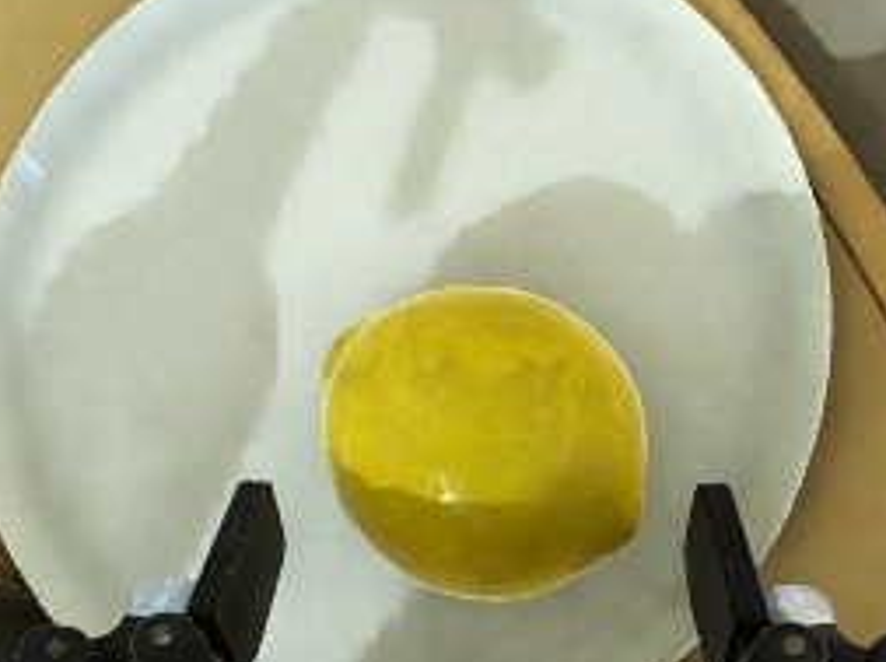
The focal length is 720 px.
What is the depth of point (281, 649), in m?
0.176
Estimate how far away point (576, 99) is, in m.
0.212
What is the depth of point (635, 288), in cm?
19.5
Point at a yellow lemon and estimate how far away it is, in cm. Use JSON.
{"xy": [481, 499], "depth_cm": 12.2}
